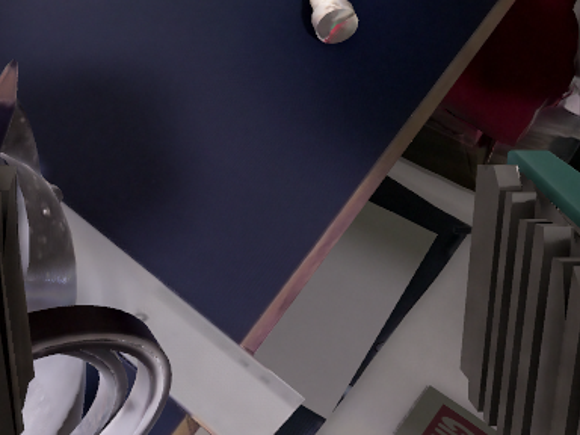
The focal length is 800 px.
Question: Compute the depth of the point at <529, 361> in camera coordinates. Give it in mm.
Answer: 61 millimetres

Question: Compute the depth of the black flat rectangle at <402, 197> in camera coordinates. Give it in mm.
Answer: 775 millimetres

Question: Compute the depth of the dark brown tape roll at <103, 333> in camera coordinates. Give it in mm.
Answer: 194 millimetres

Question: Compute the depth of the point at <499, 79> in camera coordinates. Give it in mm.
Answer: 802 millimetres

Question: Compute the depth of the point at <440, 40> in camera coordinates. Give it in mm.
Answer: 411 millimetres

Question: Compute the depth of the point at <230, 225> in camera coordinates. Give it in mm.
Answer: 345 millimetres

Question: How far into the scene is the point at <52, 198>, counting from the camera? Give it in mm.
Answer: 235 millimetres

